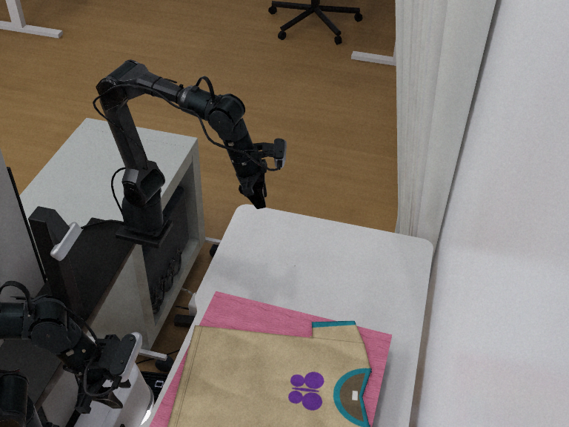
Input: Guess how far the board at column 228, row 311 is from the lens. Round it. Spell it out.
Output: One hundred sixty-five centimetres
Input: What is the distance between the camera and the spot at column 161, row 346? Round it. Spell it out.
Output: Two hundred fifty-five centimetres
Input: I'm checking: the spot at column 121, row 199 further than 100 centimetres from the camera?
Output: Yes
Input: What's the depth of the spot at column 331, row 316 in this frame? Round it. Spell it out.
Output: One hundred seventy-four centimetres
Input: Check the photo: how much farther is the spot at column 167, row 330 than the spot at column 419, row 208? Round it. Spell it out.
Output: Fifty-nine centimetres
